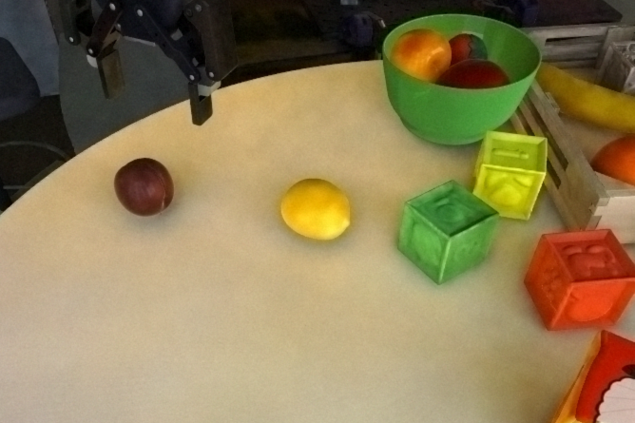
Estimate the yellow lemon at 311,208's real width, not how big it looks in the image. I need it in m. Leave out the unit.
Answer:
0.059
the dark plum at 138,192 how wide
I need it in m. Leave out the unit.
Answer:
0.053
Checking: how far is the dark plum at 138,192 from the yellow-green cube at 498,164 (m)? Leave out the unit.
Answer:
0.317
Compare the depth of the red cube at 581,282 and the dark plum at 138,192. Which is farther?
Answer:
dark plum
